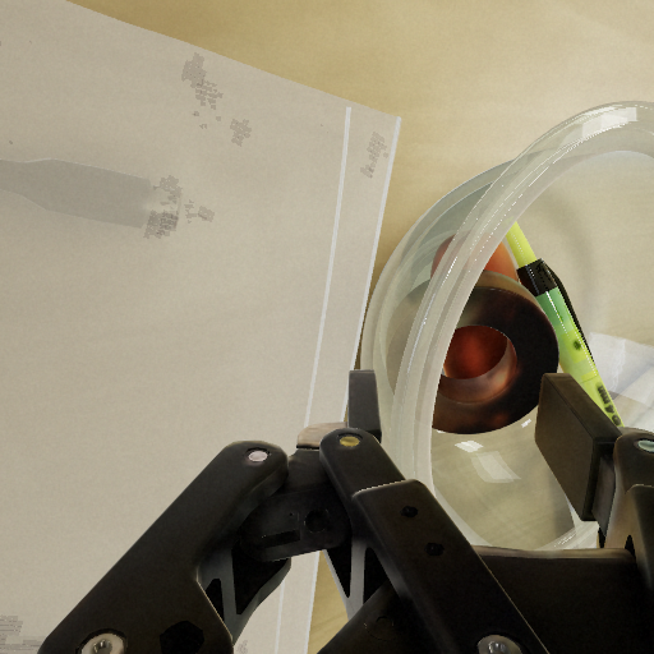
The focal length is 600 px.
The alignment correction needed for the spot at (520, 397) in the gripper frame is 3.8 cm right and 2.9 cm down.
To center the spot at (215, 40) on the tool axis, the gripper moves 7.1 cm left and 9.7 cm up.
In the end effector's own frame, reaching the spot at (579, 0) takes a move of 6.9 cm right, 12.3 cm up and 14.2 cm forward.
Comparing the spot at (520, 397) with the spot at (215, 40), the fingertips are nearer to the spot at (520, 397).
